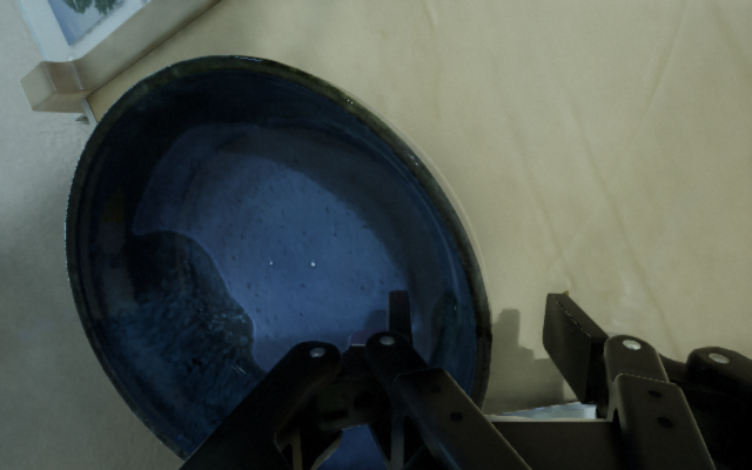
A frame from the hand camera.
Query: I need the offset from my fingertips to the point at 194,105 along my own left/right, up/down and forward/back axes. (Unit: millimeters)
Result: 109 millimeters to the left, 76 millimeters up and 20 millimeters forward.
Query: Up or down from the gripper's aim in the wrist cam: how far to the point at 269,194? (Unit: millimeters)
Result: That's 36 millimeters up, gripper frame.
Query: I'm trying to aim at the point at 738,64 — tell me the sideways and up/down shift. (Unit: millimeters)
Result: It needs 88 millimeters to the right and 89 millimeters up.
Query: The point at 738,64: how far in front of the fingers, along the direction the hand points? (Unit: millimeters)
Result: 11 millimeters along the approach axis.
Query: left shift needed to align gripper with the point at 269,194? Return a boolean.
Result: true
Query: Does the TCP fall short of the point at 269,194 after 99 millimeters along its heading? Return a boolean.
Result: false
